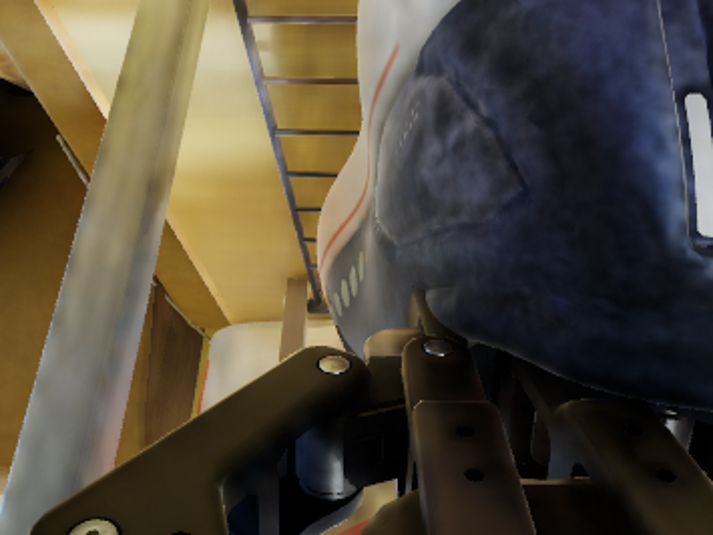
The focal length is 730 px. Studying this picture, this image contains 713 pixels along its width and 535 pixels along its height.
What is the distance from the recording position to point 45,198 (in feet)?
2.288

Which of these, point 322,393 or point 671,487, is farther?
point 322,393

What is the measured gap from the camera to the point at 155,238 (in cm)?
16.7

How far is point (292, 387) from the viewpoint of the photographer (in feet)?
0.374

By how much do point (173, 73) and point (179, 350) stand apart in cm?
61.4

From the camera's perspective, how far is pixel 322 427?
0.387 feet

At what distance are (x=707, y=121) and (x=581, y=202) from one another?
2.1 cm

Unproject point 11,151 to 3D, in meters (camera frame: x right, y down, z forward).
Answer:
(-0.339, -0.114, 0.705)

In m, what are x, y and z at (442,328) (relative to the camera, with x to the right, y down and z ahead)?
(0.016, 0.011, 0.138)

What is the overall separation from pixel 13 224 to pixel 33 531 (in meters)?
0.685

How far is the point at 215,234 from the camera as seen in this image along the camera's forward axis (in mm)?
418

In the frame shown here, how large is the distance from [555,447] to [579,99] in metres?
0.051

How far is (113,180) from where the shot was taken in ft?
0.534

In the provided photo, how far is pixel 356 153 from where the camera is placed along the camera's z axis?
0.775 ft

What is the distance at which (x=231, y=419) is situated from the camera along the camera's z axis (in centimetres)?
10.6

